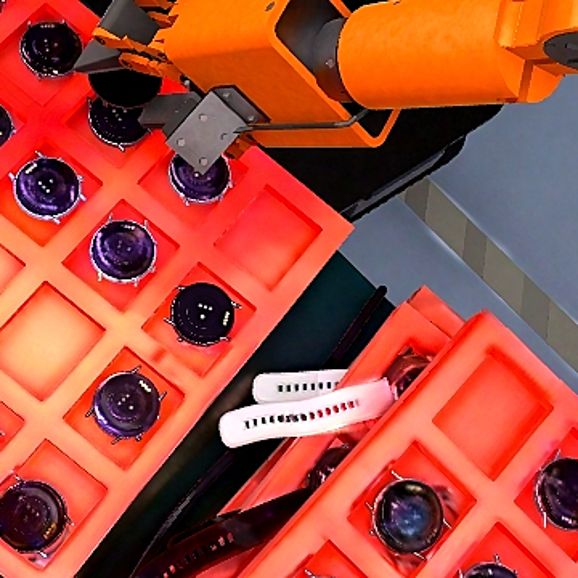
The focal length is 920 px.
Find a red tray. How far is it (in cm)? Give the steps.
Pixel: (472, 418)
Edge pixels: (500, 321), (500, 560)
Span in pixels = 560 − 321 = 239 px
Actual span ≈ 14.4 cm
Depth = focal length × actual span ÷ span in pixels = 920 × 14.4 ÷ 239 = 55.4 cm
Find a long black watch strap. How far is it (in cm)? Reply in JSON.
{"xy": [272, 514], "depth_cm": 53.9}
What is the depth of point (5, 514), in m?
0.567
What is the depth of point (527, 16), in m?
0.313
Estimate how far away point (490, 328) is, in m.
0.571
